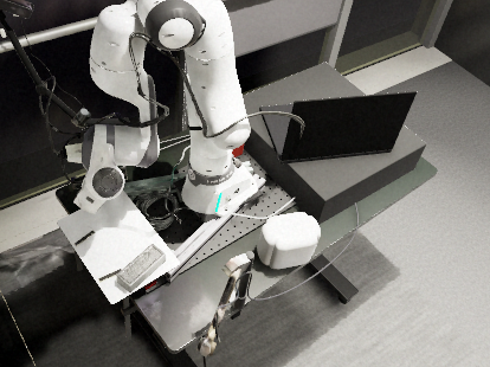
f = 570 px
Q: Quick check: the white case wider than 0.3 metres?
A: No
